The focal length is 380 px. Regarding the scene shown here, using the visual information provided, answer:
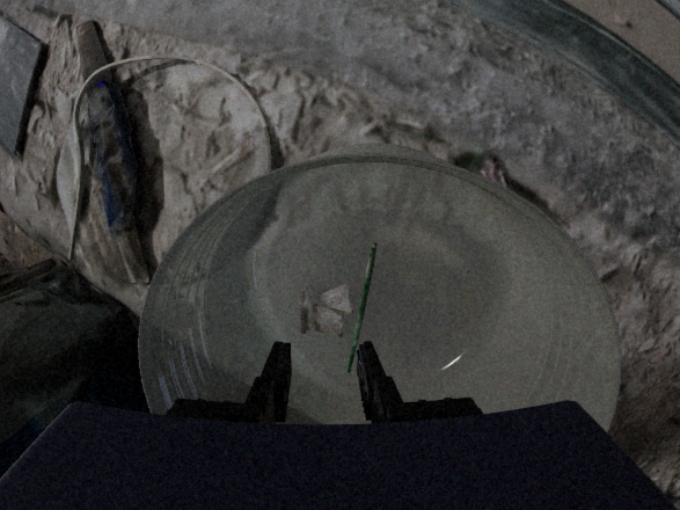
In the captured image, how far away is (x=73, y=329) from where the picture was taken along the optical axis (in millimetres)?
968

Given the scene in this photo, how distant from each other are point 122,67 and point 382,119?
0.206 metres

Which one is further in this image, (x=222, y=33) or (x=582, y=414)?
(x=222, y=33)

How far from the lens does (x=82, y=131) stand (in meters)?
0.251

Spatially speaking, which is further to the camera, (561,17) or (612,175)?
(612,175)

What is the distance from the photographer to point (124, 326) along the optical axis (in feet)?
3.728

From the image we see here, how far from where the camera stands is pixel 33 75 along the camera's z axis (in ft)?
0.828

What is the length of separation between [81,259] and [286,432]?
291mm

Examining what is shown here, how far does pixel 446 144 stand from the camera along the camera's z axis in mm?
215

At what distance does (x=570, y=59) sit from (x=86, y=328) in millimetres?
1312

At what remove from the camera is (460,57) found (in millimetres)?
195

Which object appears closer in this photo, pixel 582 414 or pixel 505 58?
pixel 582 414

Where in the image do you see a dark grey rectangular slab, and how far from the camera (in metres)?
(14, 64), 0.253 metres

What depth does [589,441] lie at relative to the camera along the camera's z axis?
0.071m

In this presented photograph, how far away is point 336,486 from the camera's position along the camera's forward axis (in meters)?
0.066

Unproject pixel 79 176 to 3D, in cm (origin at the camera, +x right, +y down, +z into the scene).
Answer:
(-20.7, -6.2, 25.2)

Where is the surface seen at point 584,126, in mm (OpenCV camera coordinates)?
(149, -76, 191)

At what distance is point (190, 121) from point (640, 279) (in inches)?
13.13
